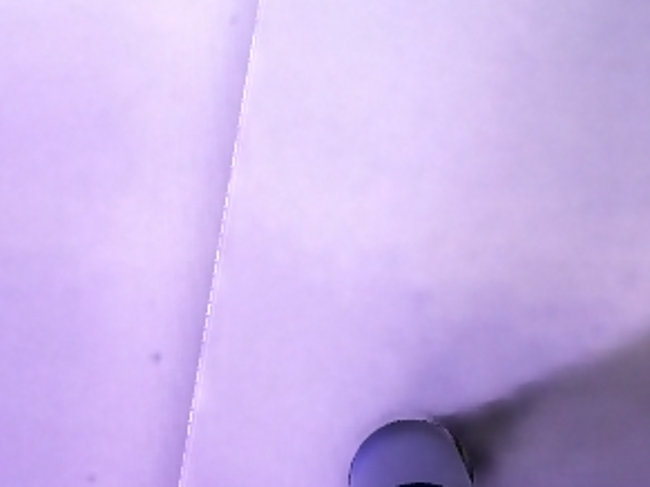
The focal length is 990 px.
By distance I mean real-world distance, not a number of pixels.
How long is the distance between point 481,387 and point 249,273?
0.116 ft

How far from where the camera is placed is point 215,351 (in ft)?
0.447

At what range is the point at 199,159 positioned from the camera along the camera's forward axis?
0.151 m

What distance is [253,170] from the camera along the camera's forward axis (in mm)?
136

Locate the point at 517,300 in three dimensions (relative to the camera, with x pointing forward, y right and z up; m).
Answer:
(0.134, 0.026, -0.008)

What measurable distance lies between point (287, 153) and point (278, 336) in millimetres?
25

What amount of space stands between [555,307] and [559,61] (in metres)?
0.034

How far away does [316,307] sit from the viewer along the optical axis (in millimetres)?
136

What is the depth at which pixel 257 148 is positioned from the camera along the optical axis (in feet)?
0.448

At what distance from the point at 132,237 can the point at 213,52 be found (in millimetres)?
31

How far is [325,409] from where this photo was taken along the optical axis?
0.444 ft

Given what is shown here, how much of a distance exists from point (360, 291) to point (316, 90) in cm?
2.8

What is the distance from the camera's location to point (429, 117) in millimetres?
135

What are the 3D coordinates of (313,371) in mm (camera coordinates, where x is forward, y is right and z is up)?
(135, -1, -18)

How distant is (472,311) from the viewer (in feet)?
0.441

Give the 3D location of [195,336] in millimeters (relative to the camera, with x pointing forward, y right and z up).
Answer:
(150, -19, -14)

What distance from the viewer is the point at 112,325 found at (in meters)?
0.151
